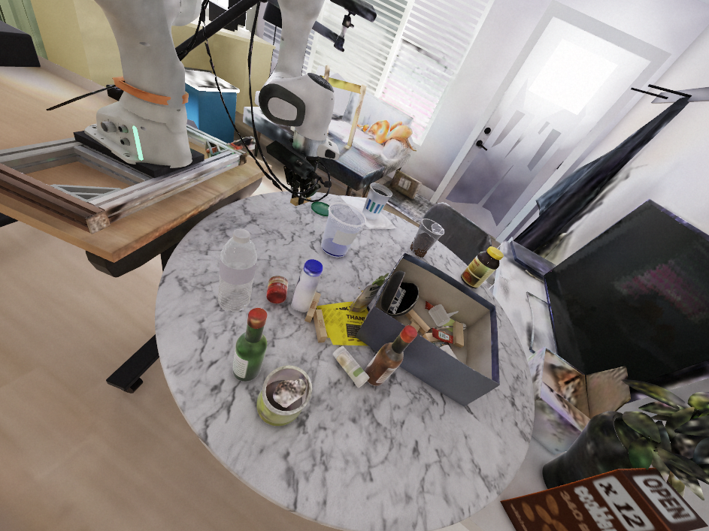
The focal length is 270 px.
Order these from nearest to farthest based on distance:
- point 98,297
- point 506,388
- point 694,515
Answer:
point 694,515 → point 506,388 → point 98,297

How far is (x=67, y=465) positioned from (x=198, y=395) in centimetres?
84.3

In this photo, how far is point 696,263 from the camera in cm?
78.8

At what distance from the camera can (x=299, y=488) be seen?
409 millimetres

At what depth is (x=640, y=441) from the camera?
1.598ft

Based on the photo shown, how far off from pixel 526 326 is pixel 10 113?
6.087ft

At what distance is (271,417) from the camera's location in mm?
438

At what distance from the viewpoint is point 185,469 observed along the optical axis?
3.056 ft

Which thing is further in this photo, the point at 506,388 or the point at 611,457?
the point at 506,388

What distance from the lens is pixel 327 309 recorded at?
26.42 inches

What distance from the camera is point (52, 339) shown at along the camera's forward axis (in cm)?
107.7

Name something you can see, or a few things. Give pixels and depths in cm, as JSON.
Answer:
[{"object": "clear cup", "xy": [433, 234], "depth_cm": 94.6}, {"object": "round tub", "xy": [278, 398], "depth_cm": 44.7}, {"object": "green bottle", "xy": [245, 372], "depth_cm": 46.4}, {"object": "potted plant", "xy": [695, 441], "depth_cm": 46.5}, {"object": "sauce bottle", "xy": [391, 363], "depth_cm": 51.0}]

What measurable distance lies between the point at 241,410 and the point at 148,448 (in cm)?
80.2

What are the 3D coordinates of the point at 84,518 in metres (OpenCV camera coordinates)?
(-0.770, 0.727, 0.792)

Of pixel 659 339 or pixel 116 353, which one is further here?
pixel 116 353

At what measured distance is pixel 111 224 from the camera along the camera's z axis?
1.904 ft

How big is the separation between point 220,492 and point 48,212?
37.85 inches

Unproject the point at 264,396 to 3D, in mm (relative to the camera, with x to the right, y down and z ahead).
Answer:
(-141, 209, 427)
